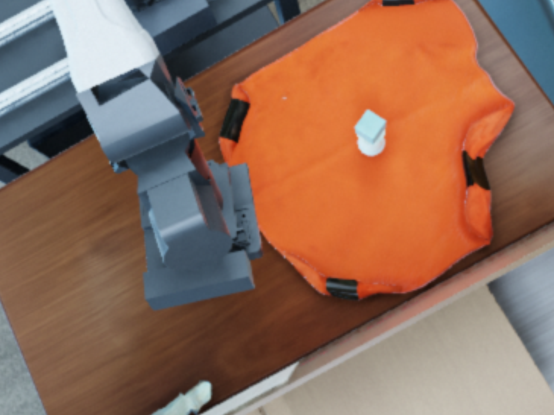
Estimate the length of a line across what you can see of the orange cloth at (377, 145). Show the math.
Physical size ~ 29.5 cm
Endpoints: (310, 39), (453, 264)
Size in pixels = sqrt((453 - 310)**2 + (264 - 39)**2) = 267 px
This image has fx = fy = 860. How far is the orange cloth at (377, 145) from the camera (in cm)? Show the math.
Distance = focal length * physical size / size in pixels = 860 * 29.5 / 267 = 95.0 cm
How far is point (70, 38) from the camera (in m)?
0.644
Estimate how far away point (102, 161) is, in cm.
100.8
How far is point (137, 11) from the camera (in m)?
1.046
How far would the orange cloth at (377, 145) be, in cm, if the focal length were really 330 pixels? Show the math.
Distance = focal length * physical size / size in pixels = 330 * 29.5 / 267 = 36.5 cm
